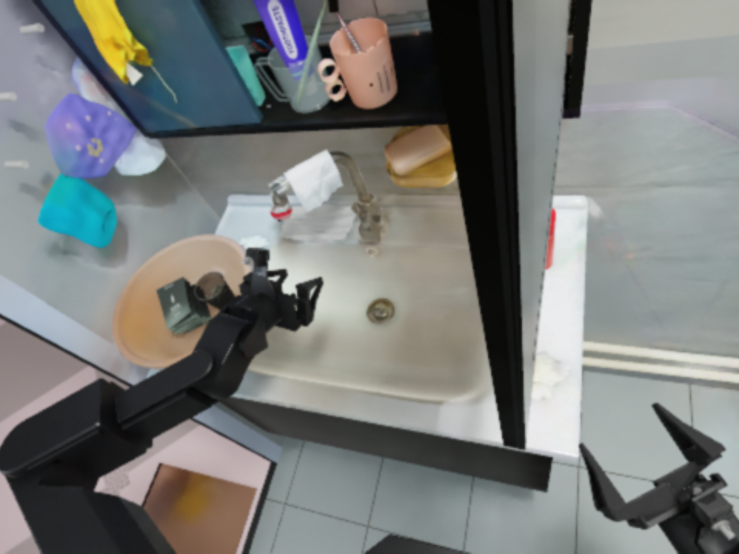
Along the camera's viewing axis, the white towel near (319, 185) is 87.5 cm out.
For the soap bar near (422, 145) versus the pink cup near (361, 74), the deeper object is the soap bar.
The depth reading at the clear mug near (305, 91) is 75.5 cm.
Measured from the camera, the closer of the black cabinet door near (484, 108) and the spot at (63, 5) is the black cabinet door near (484, 108).
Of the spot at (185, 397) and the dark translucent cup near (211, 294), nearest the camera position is the spot at (185, 397).
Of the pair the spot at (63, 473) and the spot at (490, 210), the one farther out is the spot at (63, 473).
